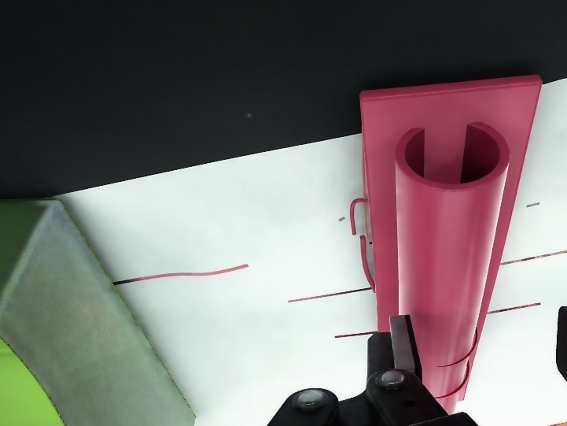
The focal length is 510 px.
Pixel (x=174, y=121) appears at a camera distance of 13.8 cm.
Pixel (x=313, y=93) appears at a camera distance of 12.8 cm.
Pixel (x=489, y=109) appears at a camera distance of 12.1 cm.
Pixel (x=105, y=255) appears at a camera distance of 18.5 cm.
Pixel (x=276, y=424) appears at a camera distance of 10.0 cm.
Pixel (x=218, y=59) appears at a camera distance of 12.4 cm.
